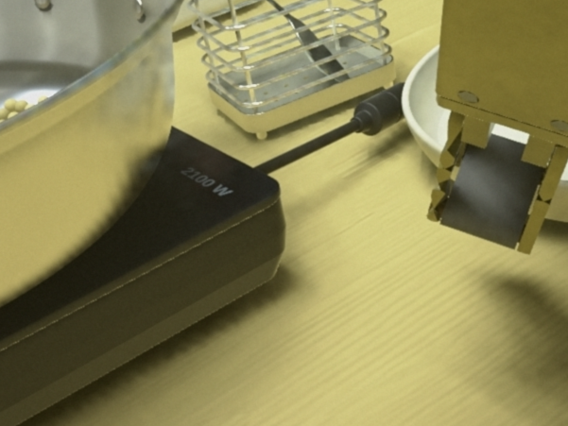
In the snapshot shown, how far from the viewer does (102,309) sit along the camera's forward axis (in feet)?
1.099

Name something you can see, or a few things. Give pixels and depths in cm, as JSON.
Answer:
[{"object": "silver wire utensil basket", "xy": [249, 80], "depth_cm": 50.6}, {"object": "black power cord", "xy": [372, 114], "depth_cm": 46.4}]

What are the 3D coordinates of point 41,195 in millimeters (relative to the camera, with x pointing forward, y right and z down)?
(287, -73, -5)

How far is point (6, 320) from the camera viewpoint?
32.4 cm

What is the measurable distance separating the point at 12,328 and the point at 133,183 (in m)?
0.064

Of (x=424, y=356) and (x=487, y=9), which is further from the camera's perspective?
(x=424, y=356)

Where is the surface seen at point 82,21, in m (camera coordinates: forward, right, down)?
(0.449, -0.095, -0.090)

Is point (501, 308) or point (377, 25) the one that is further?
point (377, 25)

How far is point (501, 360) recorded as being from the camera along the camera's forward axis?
1.100ft

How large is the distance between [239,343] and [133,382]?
4.4cm

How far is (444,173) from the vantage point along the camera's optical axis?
0.274 m

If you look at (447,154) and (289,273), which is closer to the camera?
(447,154)

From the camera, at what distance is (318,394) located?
33.9cm

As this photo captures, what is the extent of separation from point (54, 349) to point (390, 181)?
19.4 centimetres

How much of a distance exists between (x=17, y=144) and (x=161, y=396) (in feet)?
0.420

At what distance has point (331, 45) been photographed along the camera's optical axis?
59.4 cm

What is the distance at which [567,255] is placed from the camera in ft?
1.247

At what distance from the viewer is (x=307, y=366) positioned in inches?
13.91
